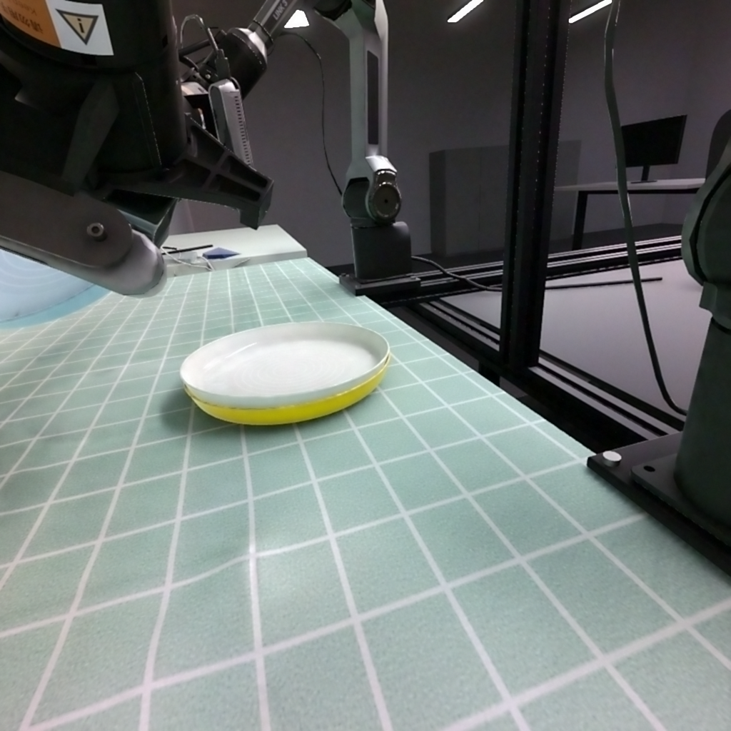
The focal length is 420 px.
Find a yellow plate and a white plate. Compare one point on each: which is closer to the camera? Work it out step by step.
Yellow plate: pixel (245, 413), depth ≈ 30.3 cm
White plate: pixel (260, 356), depth ≈ 42.1 cm
Comparison: 30.3 < 42.1
Closer to the camera: yellow plate
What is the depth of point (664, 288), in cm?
65.9
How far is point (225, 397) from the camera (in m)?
0.300
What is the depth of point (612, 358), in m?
0.439
